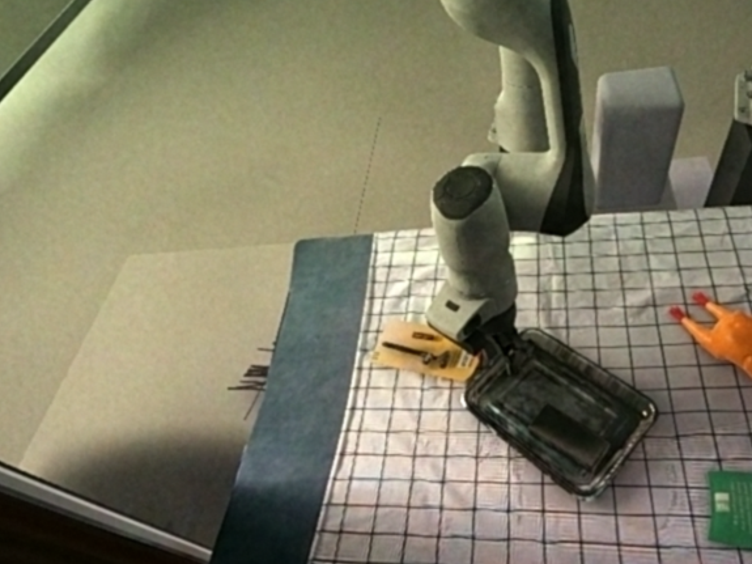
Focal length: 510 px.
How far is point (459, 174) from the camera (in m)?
0.567
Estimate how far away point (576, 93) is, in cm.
55.4
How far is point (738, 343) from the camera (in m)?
0.722
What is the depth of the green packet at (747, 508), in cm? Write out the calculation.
True span: about 9.8 cm
Opposite edges: (747, 472), (747, 547)
Span in the image = 547 - 472 = 75 px
Depth = focal length * true span / span in the image = 510 * 9.8 / 75 = 66.6 cm
